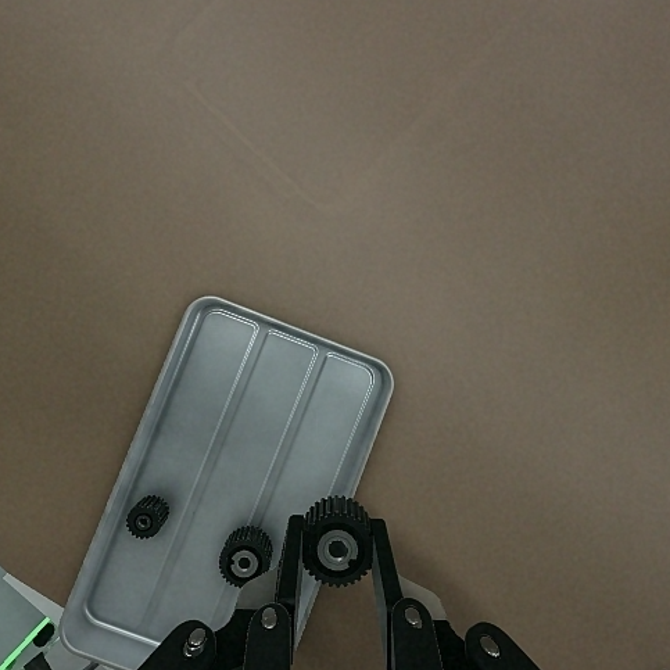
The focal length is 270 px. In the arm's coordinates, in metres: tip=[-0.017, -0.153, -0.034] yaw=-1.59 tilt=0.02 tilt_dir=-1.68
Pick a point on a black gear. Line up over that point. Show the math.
Black gear: at (244, 562)
Spot straight below the gripper: (332, 461)
Offset right in the picture ≈ -0.057 m
Offset up in the picture ≈ -0.062 m
Picture right, in the arm's axes = (cos(yaw), sin(yaw)) = (cos(-1.59), sin(-1.59)) = (-0.019, -1.000)
Picture up, in the arm's axes = (-sin(yaw), cos(yaw)) = (1.000, -0.019)
Move = offset right × picture right + offset up × picture up = -0.057 × (-0.019, -1.000) + (-0.062) × (1.000, -0.019) = (-0.061, 0.058) m
New position = tip + move = (-0.017, -0.153) + (-0.061, 0.058) = (-0.078, -0.095) m
Distance to move = √((-0.061)² + 0.058²) = 0.084 m
Already lined up (within 0.02 m)? 0.084 ≥ 0.02, so no
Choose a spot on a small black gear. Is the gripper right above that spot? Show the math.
Small black gear: at (156, 516)
Spot straight below the gripper: (332, 461)
Offset right in the picture ≈ -0.112 m
Offset up in the picture ≈ -0.028 m
Picture right, in the arm's axes = (cos(yaw), sin(yaw)) = (cos(-1.59), sin(-1.59)) = (-0.019, -1.000)
Picture up, in the arm's axes = (-sin(yaw), cos(yaw)) = (1.000, -0.019)
Move = offset right × picture right + offset up × picture up = -0.112 × (-0.019, -1.000) + (-0.028) × (1.000, -0.019) = (-0.026, 0.113) m
New position = tip + move = (-0.017, -0.153) + (-0.026, 0.113) = (-0.043, -0.040) m
Distance to move = √((-0.026)² + 0.113²) = 0.116 m
Lined up (within 0.02 m)? 0.116 ≥ 0.02, so no
